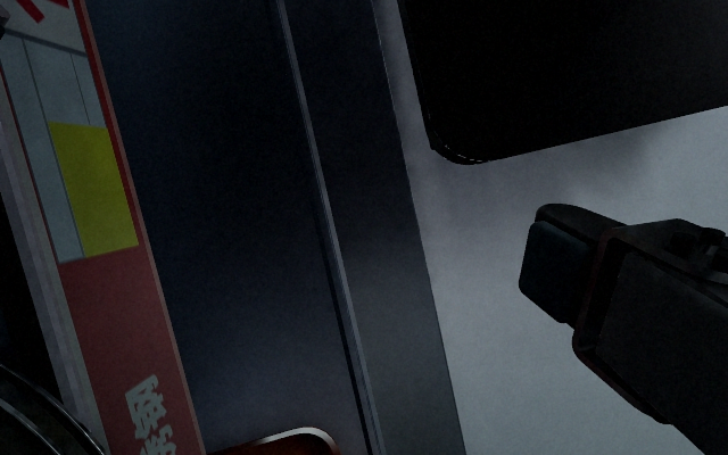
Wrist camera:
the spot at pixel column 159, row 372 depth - 14 cm
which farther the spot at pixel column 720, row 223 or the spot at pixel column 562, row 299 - the spot at pixel column 720, row 223
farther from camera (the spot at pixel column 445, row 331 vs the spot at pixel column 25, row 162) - the spot at pixel column 445, row 331
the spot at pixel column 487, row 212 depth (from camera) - 98 cm
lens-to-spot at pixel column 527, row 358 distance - 101 cm
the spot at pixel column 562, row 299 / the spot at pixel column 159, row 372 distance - 13 cm
